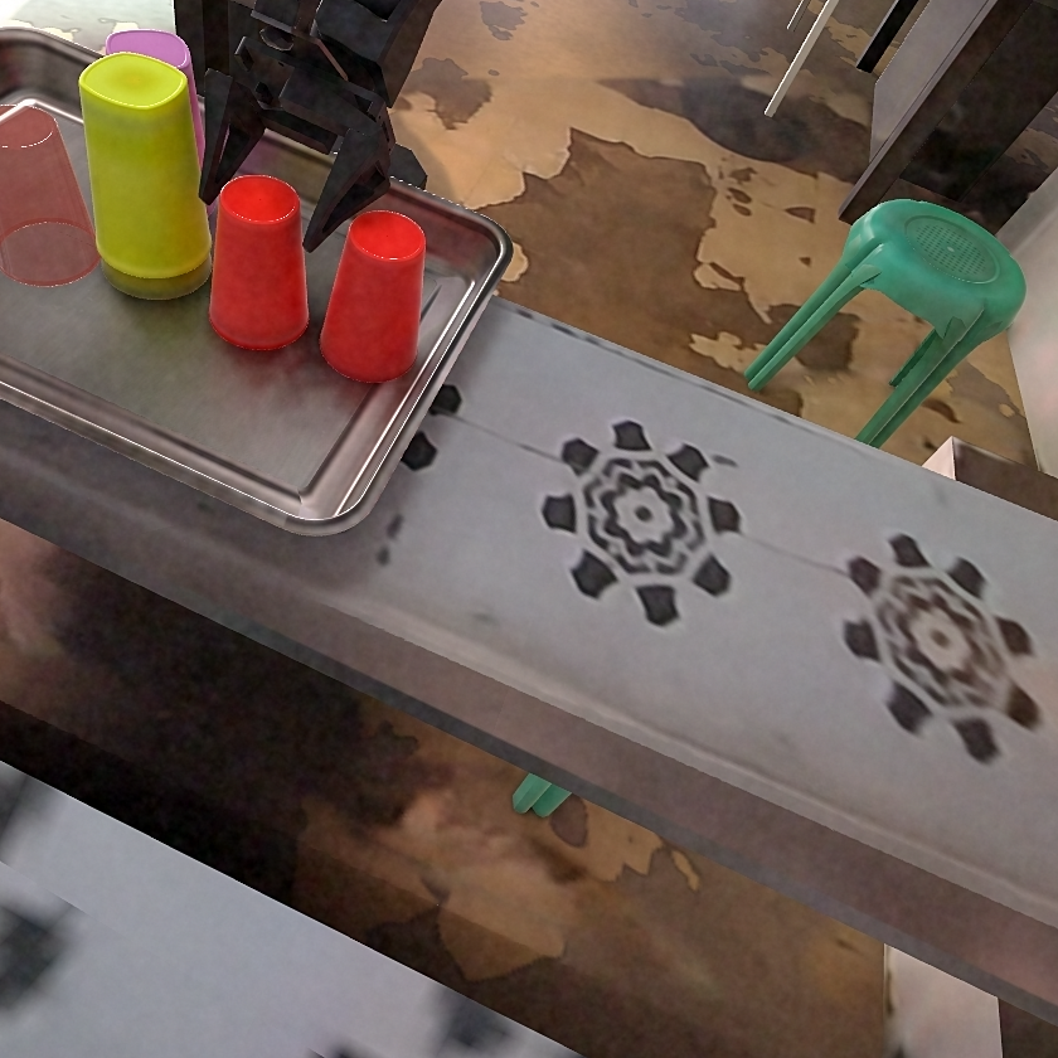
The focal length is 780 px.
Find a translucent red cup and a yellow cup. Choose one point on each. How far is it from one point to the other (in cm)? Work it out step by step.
Translucent red cup: at (20, 169), depth ~ 49.8 cm
Yellow cup: at (135, 131), depth ~ 47.7 cm
Difference in the image plane ~ 8.3 cm
Depth difference = 49.8 - 47.7 = 2.1 cm
Straight-line distance = sqrt(difference in the image plane**2 + depth difference**2) = sqrt(8.3**2 + 2.1**2) = 8.6 cm
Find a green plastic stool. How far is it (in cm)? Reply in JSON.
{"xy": [966, 290], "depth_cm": 143.5}
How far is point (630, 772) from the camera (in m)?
0.446
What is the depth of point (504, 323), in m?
0.645
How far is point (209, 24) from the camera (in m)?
1.223
